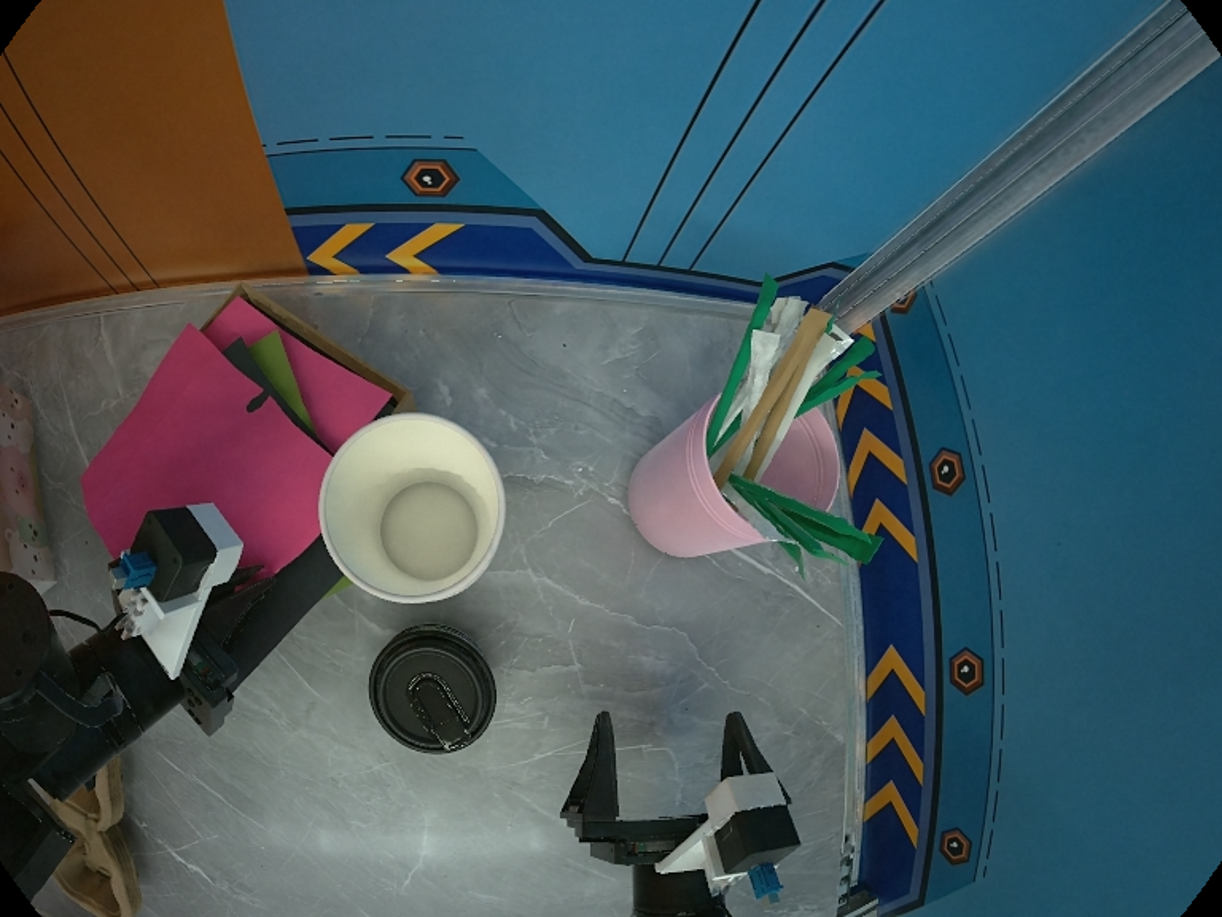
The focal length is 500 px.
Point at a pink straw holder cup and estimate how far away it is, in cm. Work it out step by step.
Position in the image: (662, 492)
Edges: (670, 433), (707, 553)
Size in pixels = √((707 - 670)² + (553 - 433)²) = 126 px
Real size ≈ 9.5 cm
Depth = focal length · real size / size in pixels = 500 · 9.5 / 126 = 37.7 cm
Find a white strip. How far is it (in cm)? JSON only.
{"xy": [759, 341], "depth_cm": 26.0}
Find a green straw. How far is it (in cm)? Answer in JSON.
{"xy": [718, 422], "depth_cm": 31.2}
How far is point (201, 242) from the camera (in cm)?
34.1
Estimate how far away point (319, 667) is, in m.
0.328
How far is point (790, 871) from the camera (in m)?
0.375
